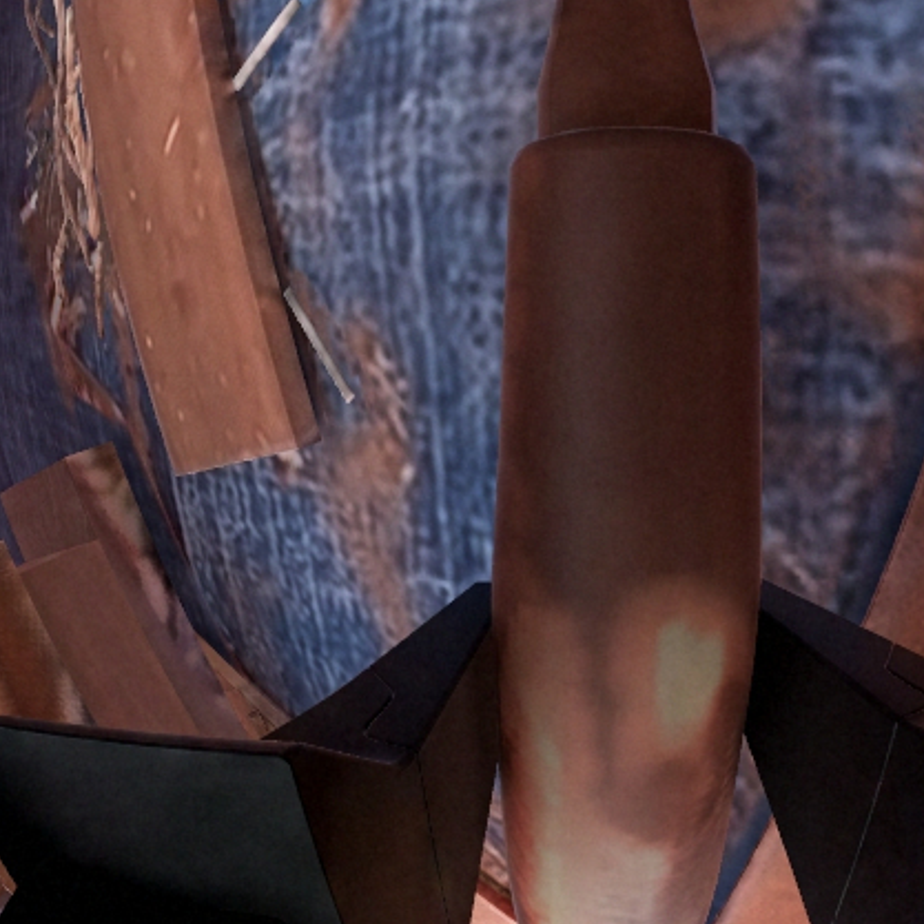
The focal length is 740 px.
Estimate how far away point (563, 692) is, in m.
0.078
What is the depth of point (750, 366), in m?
0.074
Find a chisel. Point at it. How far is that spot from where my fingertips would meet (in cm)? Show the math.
Where the fingertips would meet: pixel (601, 611), depth ≈ 11.3 cm
Chisel: pixel (597, 683), depth ≈ 7.7 cm
Forward = object depth - fingertip depth = 7.7 - 11.3 = -3.6 cm
Right of the fingertips ≈ -0.3 cm
Down from the fingertips ≈ 0.2 cm
Distance = √(forward² + right² + down²) = √((-3.6)² + (-0.3)² + 0.2²) = 3.6 cm
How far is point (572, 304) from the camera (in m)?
0.069
